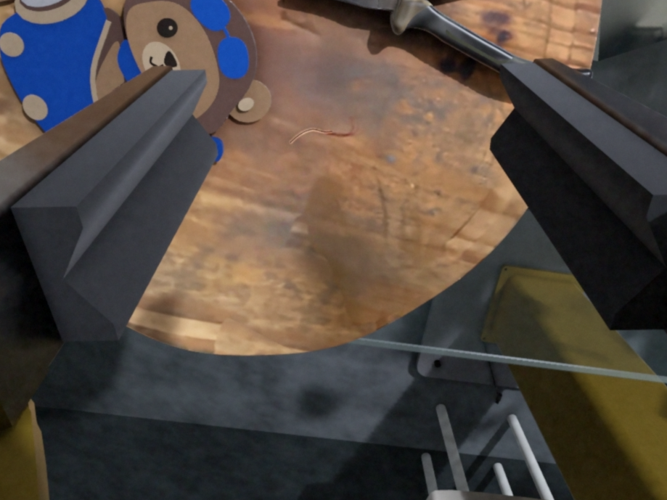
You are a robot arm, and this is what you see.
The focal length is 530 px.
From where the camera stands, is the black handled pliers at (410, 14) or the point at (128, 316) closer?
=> point at (128, 316)
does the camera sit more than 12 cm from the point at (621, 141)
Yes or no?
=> no
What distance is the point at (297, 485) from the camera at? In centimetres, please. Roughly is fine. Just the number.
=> 145
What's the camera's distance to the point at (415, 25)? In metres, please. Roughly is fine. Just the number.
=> 0.25
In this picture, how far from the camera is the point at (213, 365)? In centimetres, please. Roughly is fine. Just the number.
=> 129
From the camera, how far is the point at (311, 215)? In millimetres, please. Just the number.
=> 299
